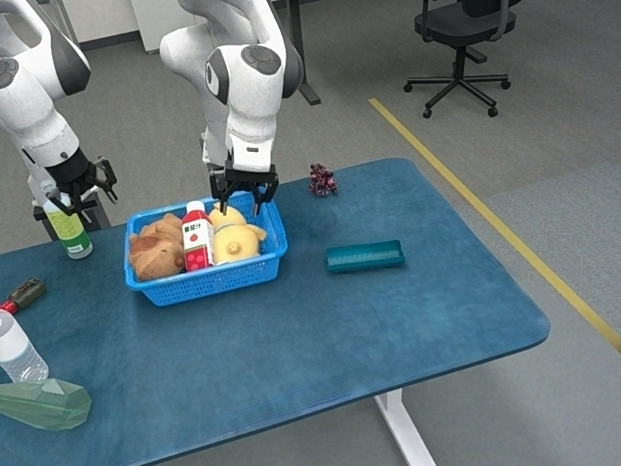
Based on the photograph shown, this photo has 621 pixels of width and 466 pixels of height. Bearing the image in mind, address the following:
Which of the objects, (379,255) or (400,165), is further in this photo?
(400,165)

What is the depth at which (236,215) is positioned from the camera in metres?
1.230

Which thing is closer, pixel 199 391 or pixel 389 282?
pixel 199 391

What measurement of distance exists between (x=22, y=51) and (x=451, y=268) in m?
1.122

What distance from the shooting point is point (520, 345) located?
3.279 feet

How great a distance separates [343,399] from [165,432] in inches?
12.66

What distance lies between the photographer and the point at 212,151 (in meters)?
1.538

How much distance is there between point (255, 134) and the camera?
3.019ft

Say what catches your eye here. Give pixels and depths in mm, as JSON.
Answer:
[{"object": "small dark bottle", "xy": [33, 286], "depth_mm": 1201}, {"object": "green spray bottle", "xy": [44, 413], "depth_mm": 889}, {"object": "clear water bottle", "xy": [3, 334], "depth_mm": 921}, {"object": "red bottle", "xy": [198, 239], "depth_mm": 1134}, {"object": "teal trough", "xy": [362, 254], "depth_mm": 1211}, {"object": "brown capybara plush toy", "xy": [163, 250], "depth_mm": 1076}]

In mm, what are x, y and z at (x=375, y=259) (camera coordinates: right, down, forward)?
(149, 61, 1207)

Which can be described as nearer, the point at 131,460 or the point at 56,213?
the point at 131,460

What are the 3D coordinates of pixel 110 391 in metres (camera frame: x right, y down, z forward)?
(-0.387, 0.305, 1.001)

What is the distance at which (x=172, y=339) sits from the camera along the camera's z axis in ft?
3.559

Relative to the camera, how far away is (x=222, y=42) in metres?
1.338

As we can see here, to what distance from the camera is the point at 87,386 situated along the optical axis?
101.5 cm

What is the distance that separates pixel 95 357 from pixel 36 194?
0.618m

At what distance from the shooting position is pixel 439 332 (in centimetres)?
103.8

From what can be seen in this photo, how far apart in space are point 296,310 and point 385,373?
23.8 centimetres
